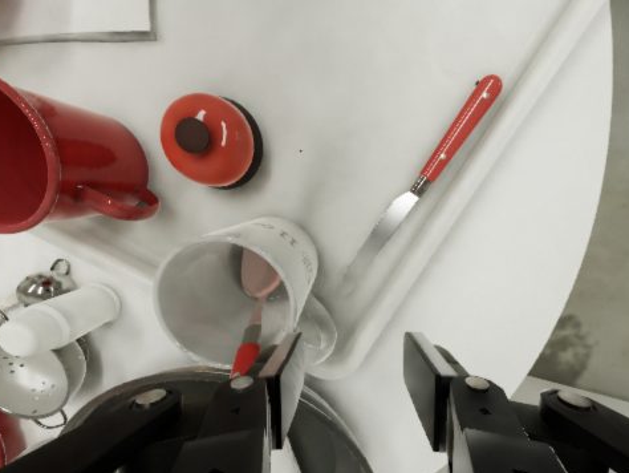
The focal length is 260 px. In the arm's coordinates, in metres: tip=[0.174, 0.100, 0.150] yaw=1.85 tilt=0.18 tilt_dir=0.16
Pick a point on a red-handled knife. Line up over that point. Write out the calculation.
Red-handled knife: at (352, 275)
Spot straight below the gripper: (353, 266)
Error right in the picture ≈ -0.002 m
Error up in the picture ≈ -0.009 m
Picture right, in the arm's axes = (cos(yaw), sin(yaw)) = (cos(1.85), sin(1.85)) = (-0.276, 0.961)
Picture up, in the arm's axes = (-sin(yaw), cos(yaw)) = (-0.961, -0.276)
Move = error right * picture right + error up * picture up = -0.002 * (-0.276, 0.961) + (-0.009) * (-0.961, -0.276) = (0.009, 0.001) m
New position = tip + move = (0.174, 0.100) + (0.009, 0.001) = (0.183, 0.101) m
Distance to move = sqrt(0.009^2 + 0.001^2) = 0.009 m
Already lined up (within 0.02 m)? 0.009 < 0.02, so yes
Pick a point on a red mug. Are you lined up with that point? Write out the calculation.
Red mug: at (45, 146)
Spot straight below the gripper: (353, 266)
Error right in the picture ≈ -0.169 m
Error up in the picture ≈ 0.089 m
Picture right, in the arm's axes = (cos(yaw), sin(yaw)) = (cos(1.85), sin(1.85)) = (-0.276, 0.961)
Picture up, in the arm's axes = (-sin(yaw), cos(yaw)) = (-0.961, -0.276)
Move = error right * picture right + error up * picture up = -0.169 * (-0.276, 0.961) + 0.089 * (-0.961, -0.276) = (-0.039, -0.187) m
New position = tip + move = (0.174, 0.100) + (-0.039, -0.187) = (0.135, -0.087) m
Distance to move = sqrt((-0.039)^2 + (-0.187)^2) = 0.191 m
Lined up (within 0.02 m)? 0.191 >= 0.02, so no
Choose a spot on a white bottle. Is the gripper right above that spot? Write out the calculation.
White bottle: at (61, 316)
Spot straight below the gripper: (353, 266)
Error right in the picture ≈ -0.232 m
Error up in the picture ≈ -0.031 m
Picture right, in the arm's axes = (cos(yaw), sin(yaw)) = (cos(1.85), sin(1.85)) = (-0.276, 0.961)
Picture up, in the arm's axes = (-sin(yaw), cos(yaw)) = (-0.961, -0.276)
Move = error right * picture right + error up * picture up = -0.232 * (-0.276, 0.961) + (-0.031) * (-0.961, -0.276) = (0.094, -0.214) m
New position = tip + move = (0.174, 0.100) + (0.094, -0.214) = (0.268, -0.114) m
Distance to move = sqrt(0.094^2 + (-0.214)^2) = 0.234 m
Lined up (within 0.02 m)? 0.234 >= 0.02, so no
